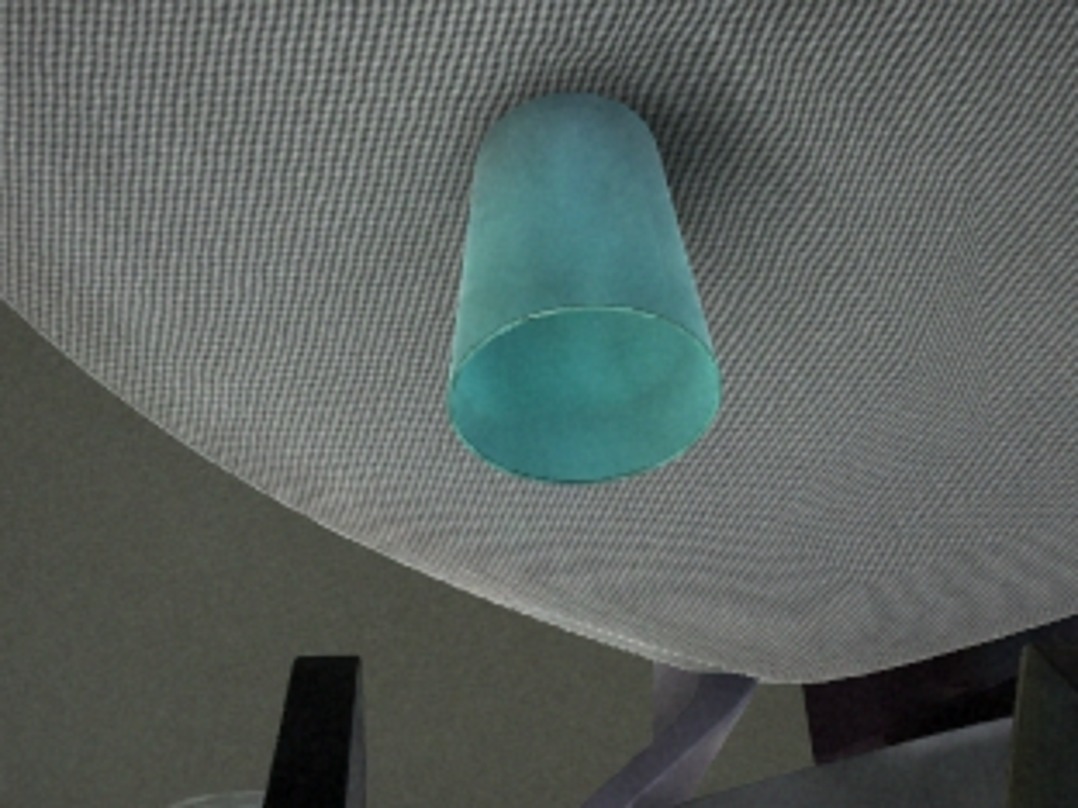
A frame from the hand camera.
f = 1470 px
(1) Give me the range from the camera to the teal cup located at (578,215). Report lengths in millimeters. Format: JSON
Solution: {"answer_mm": 255}
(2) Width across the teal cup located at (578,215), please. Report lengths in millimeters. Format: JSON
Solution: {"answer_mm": 42}
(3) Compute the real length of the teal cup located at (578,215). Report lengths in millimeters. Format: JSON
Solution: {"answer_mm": 74}
